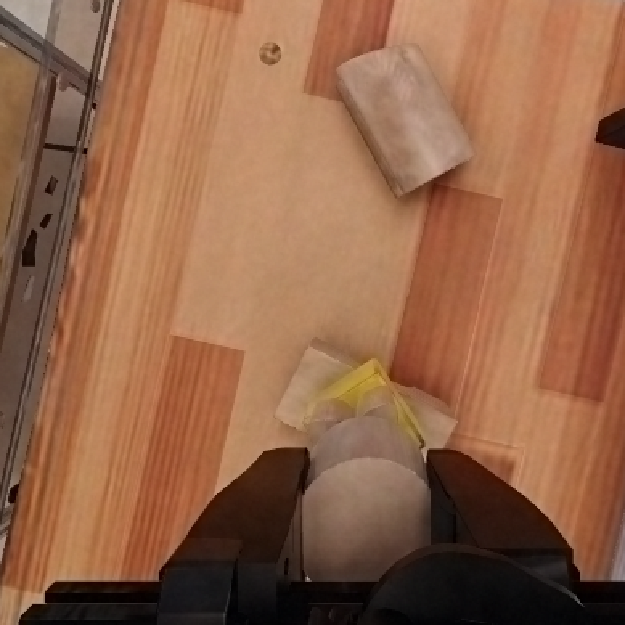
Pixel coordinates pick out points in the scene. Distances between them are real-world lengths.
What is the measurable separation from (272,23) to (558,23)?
0.380 ft

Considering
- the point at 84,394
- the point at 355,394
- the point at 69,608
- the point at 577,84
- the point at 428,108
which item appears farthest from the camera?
the point at 84,394

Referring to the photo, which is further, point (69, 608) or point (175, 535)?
point (175, 535)

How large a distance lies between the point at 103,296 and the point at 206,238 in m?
0.048

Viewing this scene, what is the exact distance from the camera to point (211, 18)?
0.228 m

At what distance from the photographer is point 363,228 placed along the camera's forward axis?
22.9 cm

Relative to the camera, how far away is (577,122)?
219 mm

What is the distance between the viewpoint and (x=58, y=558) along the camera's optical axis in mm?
249

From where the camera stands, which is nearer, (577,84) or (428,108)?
(428,108)

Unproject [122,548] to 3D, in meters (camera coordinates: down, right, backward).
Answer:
(0.097, -0.077, -0.247)

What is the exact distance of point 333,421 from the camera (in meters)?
0.150

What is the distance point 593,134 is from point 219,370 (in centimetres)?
18.1

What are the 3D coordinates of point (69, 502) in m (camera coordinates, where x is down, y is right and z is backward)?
(0.078, -0.099, -0.247)

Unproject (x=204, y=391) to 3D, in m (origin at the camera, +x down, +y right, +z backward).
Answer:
(0.032, -0.043, -0.239)

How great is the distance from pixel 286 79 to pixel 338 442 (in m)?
0.163

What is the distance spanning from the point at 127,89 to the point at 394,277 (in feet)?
0.434

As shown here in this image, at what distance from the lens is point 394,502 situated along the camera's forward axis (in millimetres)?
107

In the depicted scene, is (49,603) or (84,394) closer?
(49,603)

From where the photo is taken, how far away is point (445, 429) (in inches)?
7.99

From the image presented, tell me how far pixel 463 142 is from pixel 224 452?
0.508 feet

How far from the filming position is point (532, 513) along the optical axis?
0.284 feet

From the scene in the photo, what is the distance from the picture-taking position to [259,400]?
238mm

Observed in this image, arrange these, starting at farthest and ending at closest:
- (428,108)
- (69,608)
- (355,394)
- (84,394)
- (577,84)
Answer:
1. (84,394)
2. (577,84)
3. (428,108)
4. (355,394)
5. (69,608)
